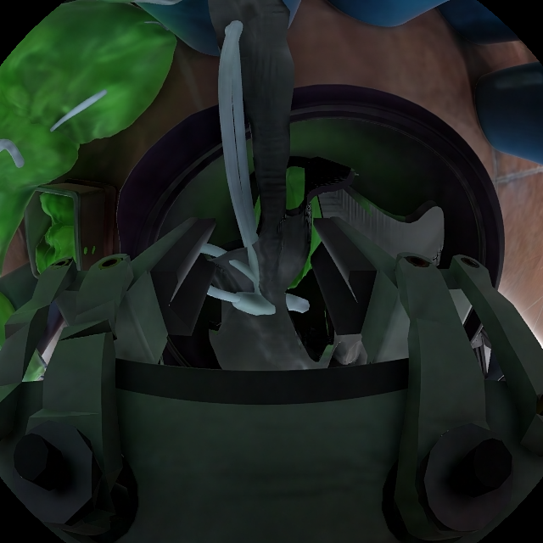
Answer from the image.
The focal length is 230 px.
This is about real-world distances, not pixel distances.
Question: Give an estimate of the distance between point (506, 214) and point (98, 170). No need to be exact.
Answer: ~97 centimeters

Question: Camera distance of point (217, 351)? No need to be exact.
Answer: ~12 centimeters

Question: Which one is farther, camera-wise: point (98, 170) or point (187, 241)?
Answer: point (98, 170)

